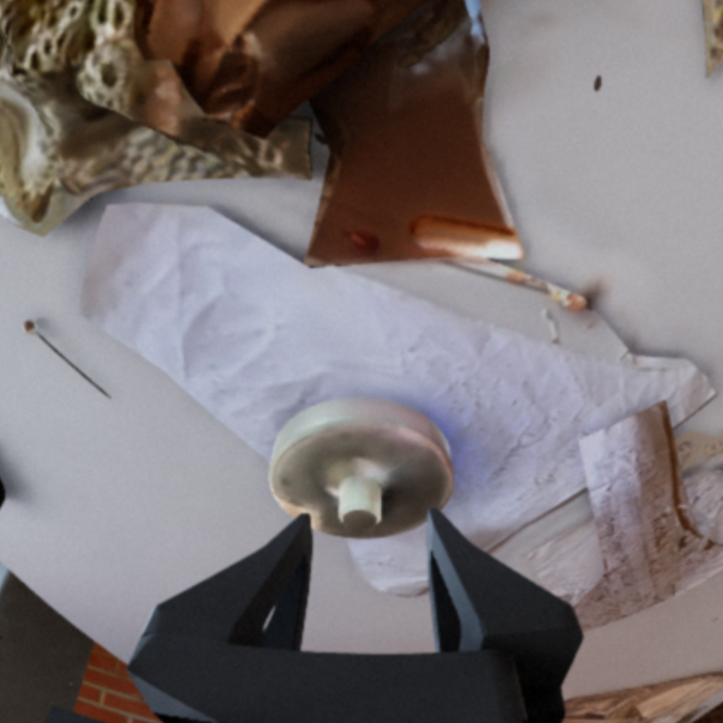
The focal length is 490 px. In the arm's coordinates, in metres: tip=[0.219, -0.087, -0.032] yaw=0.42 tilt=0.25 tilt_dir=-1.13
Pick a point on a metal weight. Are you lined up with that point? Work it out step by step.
Metal weight: at (366, 462)
Going straight down, the gripper lands at: (369, 506)
Error right in the picture ≈ 0.000 m
Error up in the picture ≈ 0.009 m
Picture right, in the arm's axes = (cos(yaw), sin(yaw)) = (cos(0.42), sin(0.42)) = (0.913, 0.408)
Picture up, in the arm's axes = (-sin(yaw), cos(yaw)) = (-0.408, 0.913)
Move = error right × picture right + error up × picture up = 0.000 × (0.913, 0.408) + 0.009 × (-0.408, 0.913) = (-0.004, 0.008) m
New position = tip + move = (0.219, -0.087) + (-0.004, 0.008) = (0.215, -0.079) m
Distance to move = √((-0.004)² + 0.008²) = 0.009 m
Lined up (within 0.02 m)? 0.009 < 0.02, so yes
